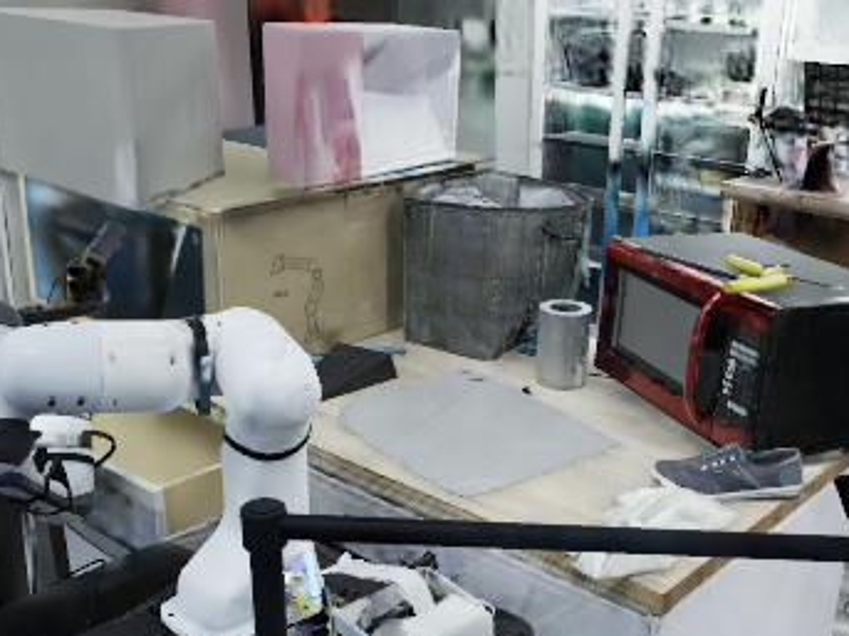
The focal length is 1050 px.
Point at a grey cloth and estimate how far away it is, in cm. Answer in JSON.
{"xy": [506, 431], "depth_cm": 183.1}
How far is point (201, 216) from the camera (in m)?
1.874
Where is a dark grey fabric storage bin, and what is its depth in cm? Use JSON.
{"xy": [528, 253], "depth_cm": 212.8}
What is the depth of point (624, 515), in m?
1.500
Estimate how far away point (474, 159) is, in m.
2.350
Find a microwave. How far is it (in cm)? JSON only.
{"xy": [664, 327], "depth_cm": 185.9}
